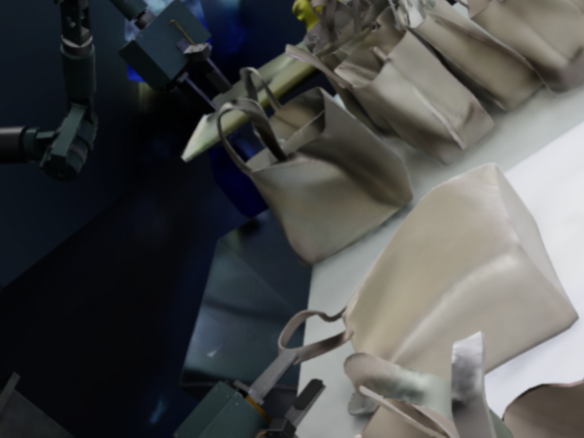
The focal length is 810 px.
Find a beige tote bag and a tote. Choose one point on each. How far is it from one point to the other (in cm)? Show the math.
Beige tote bag: pixel (318, 210), depth ~ 149.9 cm
Tote: pixel (444, 24), depth ~ 144.5 cm
Gap across the image ~ 40.5 cm
Depth gap = 149.9 - 144.5 = 5.4 cm
Total distance = sqrt(gap across the image**2 + depth gap**2) = sqrt(40.5**2 + 5.4**2) = 40.9 cm
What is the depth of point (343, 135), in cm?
138.7
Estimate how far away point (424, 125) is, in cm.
146.5
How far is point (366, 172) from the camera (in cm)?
143.5
